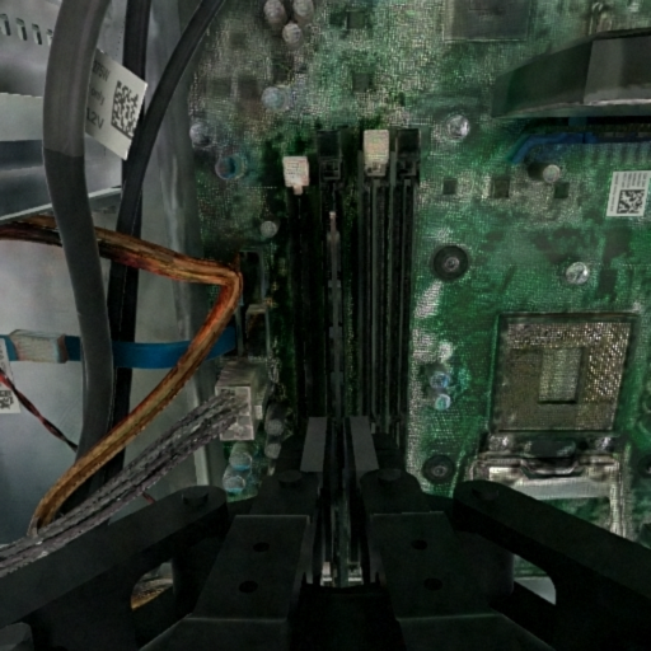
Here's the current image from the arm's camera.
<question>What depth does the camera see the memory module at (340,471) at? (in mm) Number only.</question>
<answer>146</answer>
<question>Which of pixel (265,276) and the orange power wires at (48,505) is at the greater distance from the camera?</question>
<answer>pixel (265,276)</answer>
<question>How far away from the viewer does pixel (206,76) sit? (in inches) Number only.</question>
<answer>6.0</answer>
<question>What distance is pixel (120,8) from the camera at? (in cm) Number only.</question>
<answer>15.5</answer>
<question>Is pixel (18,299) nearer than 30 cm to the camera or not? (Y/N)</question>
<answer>Y</answer>
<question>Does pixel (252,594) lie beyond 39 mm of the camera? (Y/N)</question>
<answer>Y</answer>
